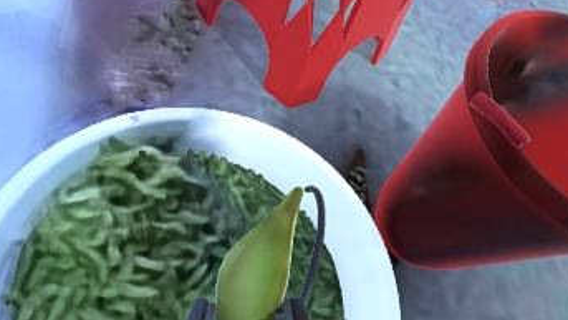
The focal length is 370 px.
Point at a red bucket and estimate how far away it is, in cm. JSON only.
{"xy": [558, 85], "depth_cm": 51.2}
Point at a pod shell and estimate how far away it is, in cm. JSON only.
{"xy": [244, 289], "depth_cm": 8.4}
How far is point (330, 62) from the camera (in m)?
0.692
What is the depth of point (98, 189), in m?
0.385
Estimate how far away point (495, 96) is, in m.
0.549
